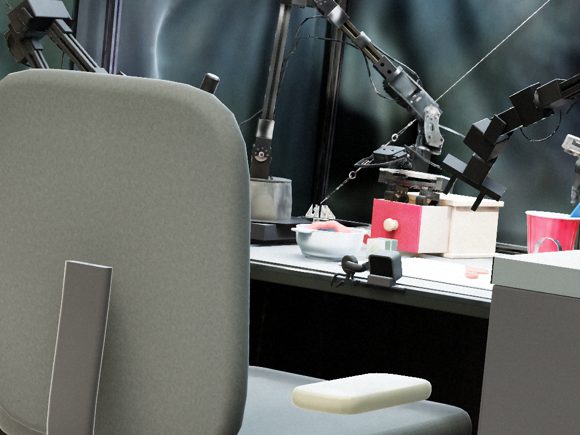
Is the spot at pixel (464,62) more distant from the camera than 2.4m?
Yes

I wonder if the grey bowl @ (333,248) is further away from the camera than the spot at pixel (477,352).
No

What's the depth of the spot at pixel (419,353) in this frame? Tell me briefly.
I'd say 3.68m.

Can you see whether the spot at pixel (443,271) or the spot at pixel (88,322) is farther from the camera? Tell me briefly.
My answer is the spot at pixel (443,271).

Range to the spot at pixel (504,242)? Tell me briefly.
The depth is 3.56m.

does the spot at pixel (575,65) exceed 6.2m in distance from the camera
No

